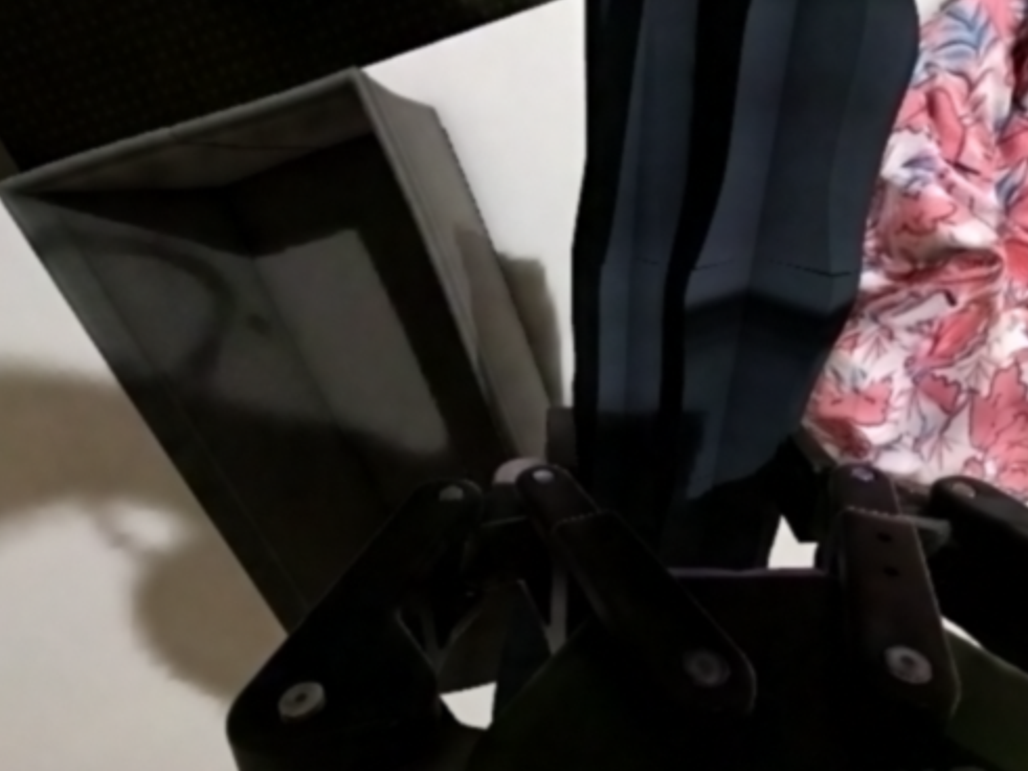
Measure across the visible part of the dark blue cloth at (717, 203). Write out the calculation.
Actual size ≈ 6.0 cm
Opposite edges: (580, 199), (868, 209)
Apparent size = √((868 - 580)² + (209 - 199)²) = 288 px
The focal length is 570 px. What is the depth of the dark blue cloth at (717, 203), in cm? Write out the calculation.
Distance from the camera = focal length · actual size / apparent size = 570 · 6.0 / 288 = 11.9 cm
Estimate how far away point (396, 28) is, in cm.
98.2
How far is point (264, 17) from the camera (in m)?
0.97
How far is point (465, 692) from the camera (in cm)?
47.9
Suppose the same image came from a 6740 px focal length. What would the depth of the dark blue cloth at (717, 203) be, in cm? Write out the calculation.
Distance from the camera = focal length · actual size / apparent size = 6740 · 6.0 / 288 = 140.4 cm
